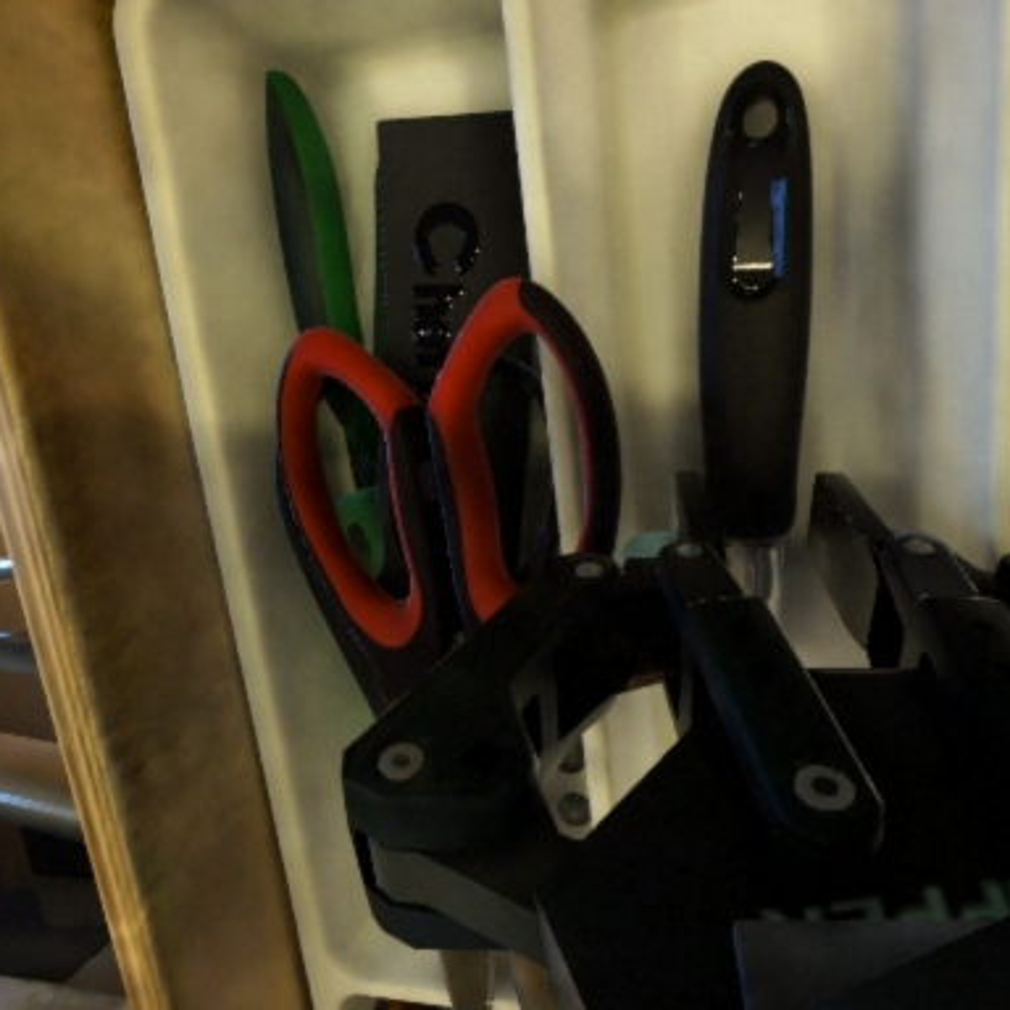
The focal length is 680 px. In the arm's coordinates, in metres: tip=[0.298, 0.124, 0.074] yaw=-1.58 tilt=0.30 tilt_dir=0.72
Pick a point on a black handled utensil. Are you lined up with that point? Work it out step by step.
Black handled utensil: at (740, 382)
Spot straight below the gripper: (752, 506)
Offset right in the picture: about -0.003 m
Offset up in the picture: about 0.031 m
Picture right, in the arm's axes = (cos(yaw), sin(yaw)) = (cos(-1.58), sin(-1.58)) = (-0.009, -1.000)
Picture up, in the arm's axes = (-sin(yaw), cos(yaw)) = (1.000, -0.009)
Move = offset right * picture right + offset up * picture up = -0.003 * (-0.009, -1.000) + 0.031 * (1.000, -0.009) = (0.031, 0.003) m
Target = tip + move = (0.298, 0.124) + (0.031, 0.003) = (0.329, 0.127) m
Distance to move = sqrt(0.031^2 + 0.003^2) = 0.031 m
Lined up (within 0.02 m)? 0.031 >= 0.02, so no
